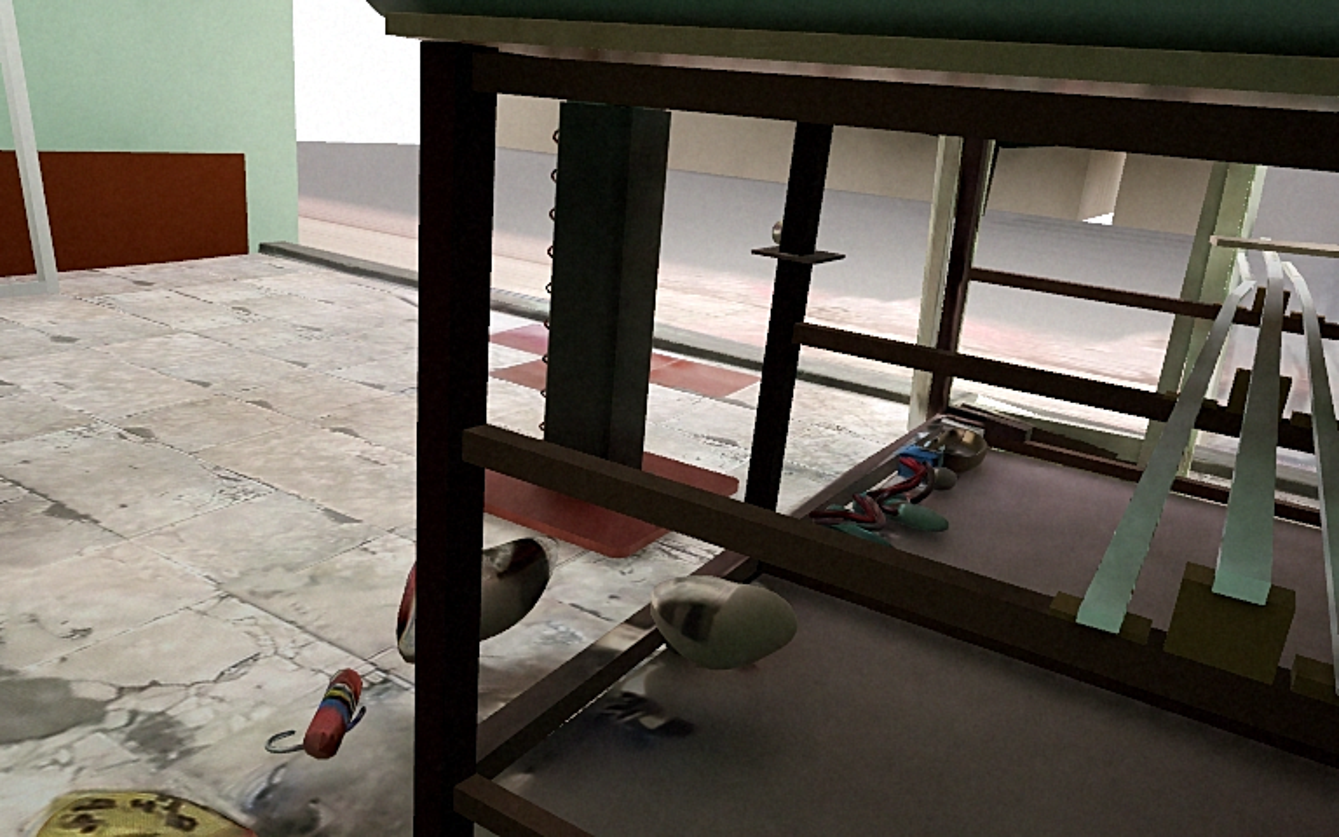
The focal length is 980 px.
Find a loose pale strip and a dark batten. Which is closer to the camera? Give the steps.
Loose pale strip: pixel (1142, 522), depth ≈ 77.7 cm
Dark batten: pixel (1017, 433), depth ≈ 234.7 cm
Comparison: 77.7 < 234.7
Closer to the camera: loose pale strip
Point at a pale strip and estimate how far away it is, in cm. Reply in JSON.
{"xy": [1243, 525], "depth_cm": 65.1}
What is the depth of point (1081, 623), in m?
0.63
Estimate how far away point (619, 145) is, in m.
1.72
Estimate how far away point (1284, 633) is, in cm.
57.7
